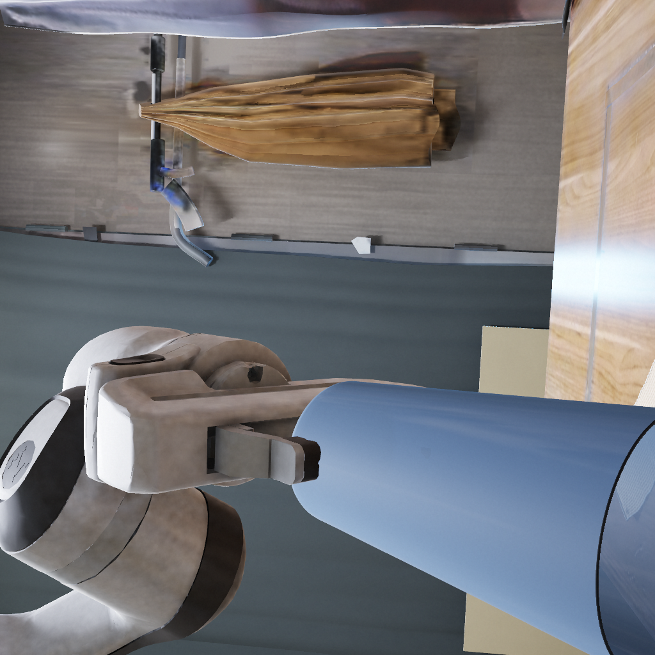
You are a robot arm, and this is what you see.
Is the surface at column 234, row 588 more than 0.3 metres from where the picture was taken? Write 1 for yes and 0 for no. 1
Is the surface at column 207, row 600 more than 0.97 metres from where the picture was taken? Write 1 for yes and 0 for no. 0
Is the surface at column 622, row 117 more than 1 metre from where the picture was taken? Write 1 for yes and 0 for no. 0
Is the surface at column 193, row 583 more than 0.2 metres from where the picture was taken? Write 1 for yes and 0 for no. 1
